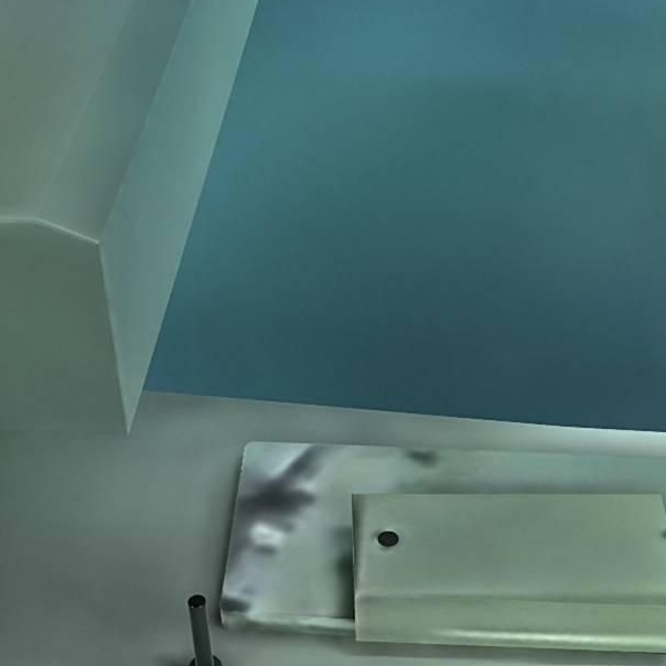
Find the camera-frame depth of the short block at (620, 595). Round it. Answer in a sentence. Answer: Seen from the camera, the short block at (620, 595) lies at a depth of 48 cm.
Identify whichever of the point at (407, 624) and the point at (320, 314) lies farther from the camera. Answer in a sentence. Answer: Checking the point at (407, 624) against the point at (320, 314), the farther from the camera turns out to be the point at (320, 314).
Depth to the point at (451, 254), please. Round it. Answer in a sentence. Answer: The camera is separated from the point at (451, 254) by 118 cm.
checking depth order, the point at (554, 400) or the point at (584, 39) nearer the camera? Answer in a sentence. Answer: Checking the point at (554, 400) against the point at (584, 39), the one with less depth is the point at (584, 39).
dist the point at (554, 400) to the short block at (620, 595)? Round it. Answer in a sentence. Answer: Measured point to point, the point at (554, 400) and the short block at (620, 595) are 79 cm apart.
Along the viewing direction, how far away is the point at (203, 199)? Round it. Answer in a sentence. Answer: From the viewpoint of this photo, the point at (203, 199) is 116 cm away.
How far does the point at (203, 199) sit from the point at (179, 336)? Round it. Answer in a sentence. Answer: Measured point to point, the point at (179, 336) and the point at (203, 199) are 14 cm apart.
